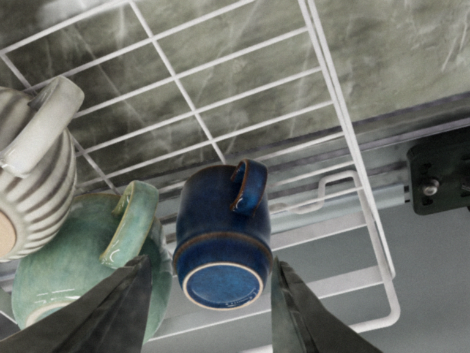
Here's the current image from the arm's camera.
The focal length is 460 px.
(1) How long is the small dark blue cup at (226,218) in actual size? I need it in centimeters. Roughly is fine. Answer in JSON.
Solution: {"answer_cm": 10}
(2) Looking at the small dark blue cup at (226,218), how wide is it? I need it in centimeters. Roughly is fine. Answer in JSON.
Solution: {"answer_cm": 6}
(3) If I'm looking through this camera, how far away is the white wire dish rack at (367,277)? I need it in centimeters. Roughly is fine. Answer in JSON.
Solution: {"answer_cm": 31}
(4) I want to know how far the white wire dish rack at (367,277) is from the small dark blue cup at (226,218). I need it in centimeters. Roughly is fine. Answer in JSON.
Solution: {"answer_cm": 11}
